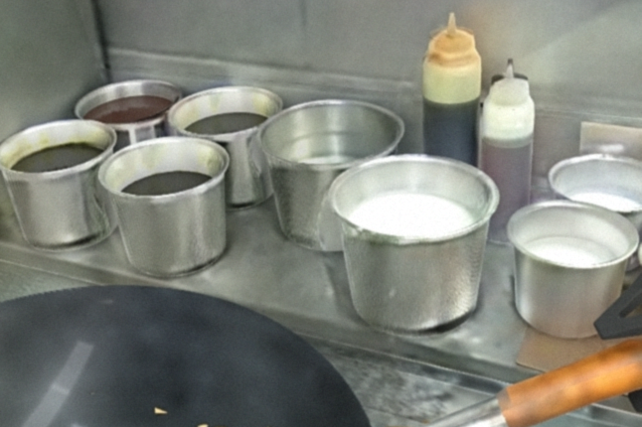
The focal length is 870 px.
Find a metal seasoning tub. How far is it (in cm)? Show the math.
Pixel: (580, 236)
Edge pixels: (538, 329), (583, 201)
Size in pixels = sqrt((583 - 538)^2 + (329 - 201)^2) = 136 px
Real size: about 14.5 cm
Depth = focal length * real size / size in pixels = 870 * 14.5 / 136 = 92.8 cm
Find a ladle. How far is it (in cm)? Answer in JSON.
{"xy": [533, 393], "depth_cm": 52.4}
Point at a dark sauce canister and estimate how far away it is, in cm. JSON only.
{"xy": [44, 156], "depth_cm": 116.1}
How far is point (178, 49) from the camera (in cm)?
130.3
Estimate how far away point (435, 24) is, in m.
1.108
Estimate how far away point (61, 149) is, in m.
1.176
